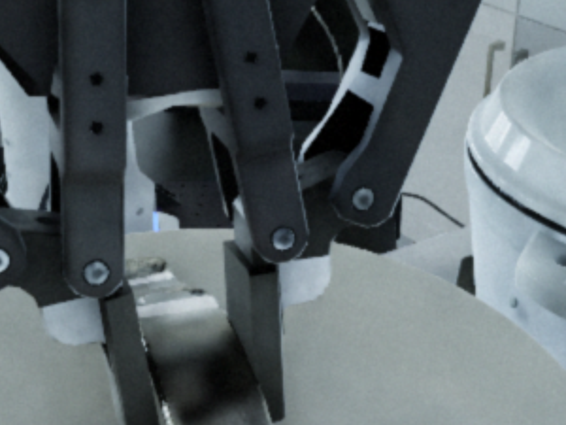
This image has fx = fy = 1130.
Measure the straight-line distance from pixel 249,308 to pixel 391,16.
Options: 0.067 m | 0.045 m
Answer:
0.067 m
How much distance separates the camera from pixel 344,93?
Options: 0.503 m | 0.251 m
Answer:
0.251 m
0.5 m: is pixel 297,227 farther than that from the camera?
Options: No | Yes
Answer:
No
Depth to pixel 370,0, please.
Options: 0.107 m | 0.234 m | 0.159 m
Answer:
0.234 m
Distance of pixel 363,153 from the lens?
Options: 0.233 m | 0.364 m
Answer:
0.233 m
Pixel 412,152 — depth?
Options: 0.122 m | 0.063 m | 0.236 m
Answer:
0.236 m
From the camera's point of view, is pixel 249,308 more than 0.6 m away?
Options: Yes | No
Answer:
No
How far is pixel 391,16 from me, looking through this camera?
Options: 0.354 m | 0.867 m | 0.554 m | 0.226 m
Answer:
0.226 m
